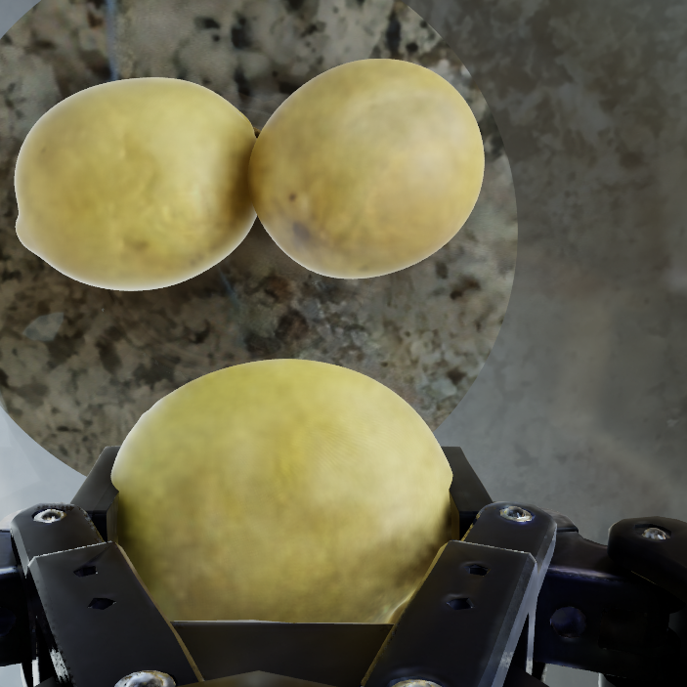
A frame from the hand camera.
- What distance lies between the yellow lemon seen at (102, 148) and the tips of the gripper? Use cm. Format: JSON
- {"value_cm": 9.6}
